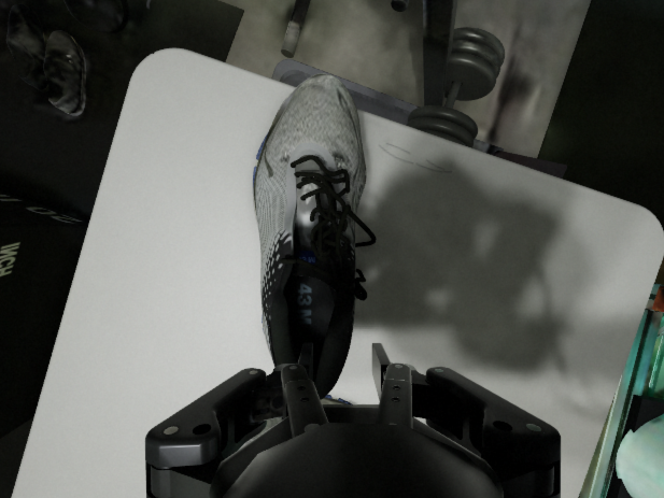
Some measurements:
depth of the grey shoe at (309,148) ... 263 millimetres
the surface at (607,107) z-depth ... 1217 millimetres
the surface at (106,205) camera range ... 320 millimetres
the grey shoe at (309,148) / the surface at (106,205) distance ... 224 millimetres
depth at the surface at (648,218) ... 347 millimetres
